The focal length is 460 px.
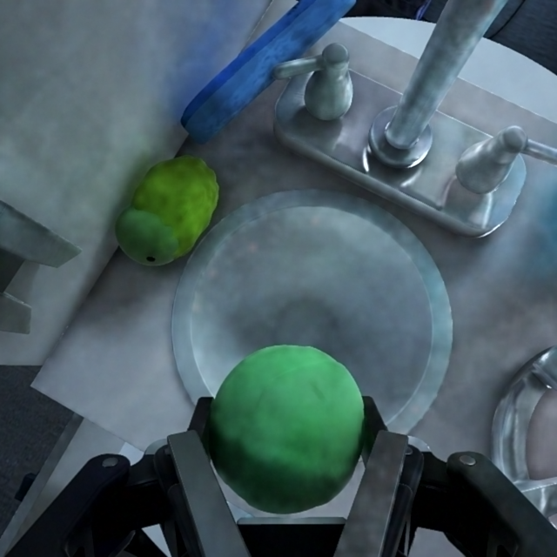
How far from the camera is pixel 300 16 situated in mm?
244

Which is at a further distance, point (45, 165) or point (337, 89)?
point (337, 89)

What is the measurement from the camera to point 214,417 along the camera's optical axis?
17.8 centimetres

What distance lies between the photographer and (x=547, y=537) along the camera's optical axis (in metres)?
0.11

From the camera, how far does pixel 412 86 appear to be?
22.5cm

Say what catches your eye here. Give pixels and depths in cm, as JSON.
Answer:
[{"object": "green ball", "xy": [309, 406], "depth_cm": 16.4}]

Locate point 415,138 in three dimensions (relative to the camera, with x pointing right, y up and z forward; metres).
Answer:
(0.078, 0.079, 0.264)

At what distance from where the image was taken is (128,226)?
0.832 feet

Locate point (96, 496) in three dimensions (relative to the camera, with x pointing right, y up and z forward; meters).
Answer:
(-0.051, -0.061, 0.130)

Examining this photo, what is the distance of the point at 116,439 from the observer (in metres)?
0.48

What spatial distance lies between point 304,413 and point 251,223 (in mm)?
151

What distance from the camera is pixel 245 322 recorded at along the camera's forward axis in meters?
0.33

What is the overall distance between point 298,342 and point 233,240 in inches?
3.65

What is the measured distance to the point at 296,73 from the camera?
242 millimetres

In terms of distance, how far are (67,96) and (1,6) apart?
0.147ft

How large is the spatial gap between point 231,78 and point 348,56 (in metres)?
0.06

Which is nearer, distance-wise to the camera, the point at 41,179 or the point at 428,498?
the point at 428,498

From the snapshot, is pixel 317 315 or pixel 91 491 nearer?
pixel 91 491
